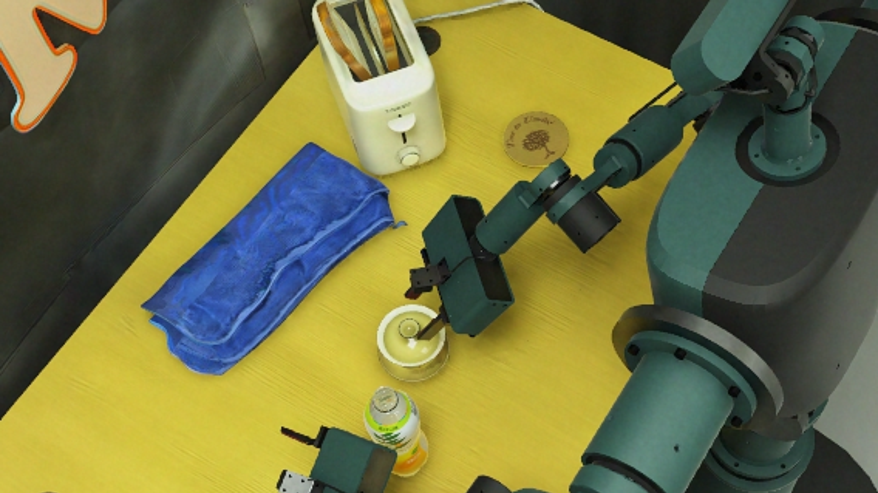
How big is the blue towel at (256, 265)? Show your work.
Real size ≈ 36.3 cm
Opposite edges: (167, 339), (369, 174)
Size in the image = √((369 - 167)² + (339 - 174)²) = 261 px
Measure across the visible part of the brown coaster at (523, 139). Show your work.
Real size ≈ 9.6 cm
Opposite edges: (502, 139), (568, 139)
Size in the image = 568 - 502 = 66 px
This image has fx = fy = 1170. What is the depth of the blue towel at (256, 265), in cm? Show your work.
Depth = focal length × real size / size in the image = 1170 × 36.3 / 261 = 162.7 cm
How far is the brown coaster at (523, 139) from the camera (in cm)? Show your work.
Depth = focal length × real size / size in the image = 1170 × 9.6 / 66 = 170.2 cm
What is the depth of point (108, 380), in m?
1.591
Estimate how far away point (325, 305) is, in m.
1.624
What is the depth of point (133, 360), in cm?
160.1
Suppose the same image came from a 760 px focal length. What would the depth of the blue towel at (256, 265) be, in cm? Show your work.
Depth = focal length × real size / size in the image = 760 × 36.3 / 261 = 105.7 cm
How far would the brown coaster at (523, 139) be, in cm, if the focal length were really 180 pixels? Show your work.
Depth = focal length × real size / size in the image = 180 × 9.6 / 66 = 26.2 cm
